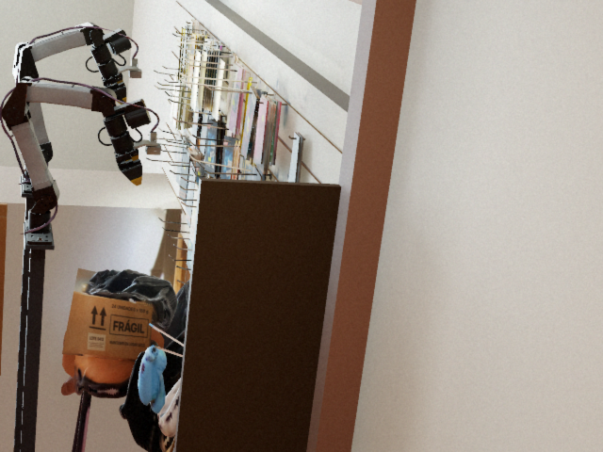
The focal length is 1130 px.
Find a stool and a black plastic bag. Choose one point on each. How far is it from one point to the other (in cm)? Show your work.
Stool: at (83, 370), depth ≈ 404.4 cm
Black plastic bag: at (153, 286), depth ≈ 404.6 cm
Offset in the image plane ≈ 39.0 cm
Depth offset = 404.6 - 404.4 = 0.2 cm
Total distance = √(offset in the image plane² + depth offset²) = √(39.0² + 0.2²) = 39.0 cm
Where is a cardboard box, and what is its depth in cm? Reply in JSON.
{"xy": [127, 339], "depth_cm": 398.9}
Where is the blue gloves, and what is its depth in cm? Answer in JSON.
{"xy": [153, 355], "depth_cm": 301.6}
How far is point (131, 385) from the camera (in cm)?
386.4
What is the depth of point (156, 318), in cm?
400.6
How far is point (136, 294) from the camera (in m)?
3.98
